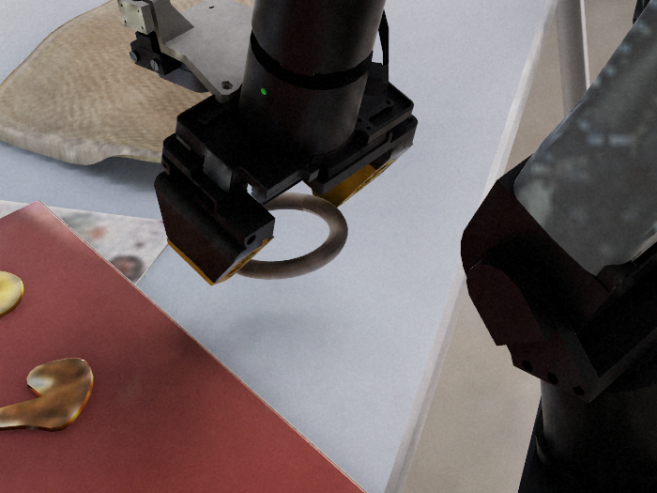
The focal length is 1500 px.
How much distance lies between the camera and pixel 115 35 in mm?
1077

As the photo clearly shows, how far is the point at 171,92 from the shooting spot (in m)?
1.006

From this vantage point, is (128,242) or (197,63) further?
(128,242)

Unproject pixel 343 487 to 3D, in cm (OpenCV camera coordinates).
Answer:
(0.7, 11.1, 69.3)

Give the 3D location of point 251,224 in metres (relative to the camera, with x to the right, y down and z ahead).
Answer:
(-0.036, -0.010, 0.704)

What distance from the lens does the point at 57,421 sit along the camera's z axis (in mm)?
751

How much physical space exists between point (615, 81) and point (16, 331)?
414 millimetres

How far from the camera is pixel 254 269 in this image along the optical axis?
0.762 meters

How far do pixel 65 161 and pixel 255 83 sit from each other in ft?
1.103

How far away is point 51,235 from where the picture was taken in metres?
0.891

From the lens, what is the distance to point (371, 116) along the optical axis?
724 mm

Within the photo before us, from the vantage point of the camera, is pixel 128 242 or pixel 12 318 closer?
pixel 12 318

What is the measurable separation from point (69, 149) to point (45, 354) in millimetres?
217

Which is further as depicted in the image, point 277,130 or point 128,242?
point 128,242

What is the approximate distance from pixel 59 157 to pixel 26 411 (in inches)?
10.66

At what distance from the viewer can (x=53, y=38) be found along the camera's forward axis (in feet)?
3.592

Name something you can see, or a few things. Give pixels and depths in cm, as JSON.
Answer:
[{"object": "brown ring", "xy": [318, 254], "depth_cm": 76.5}]

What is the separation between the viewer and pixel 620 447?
63.1 cm
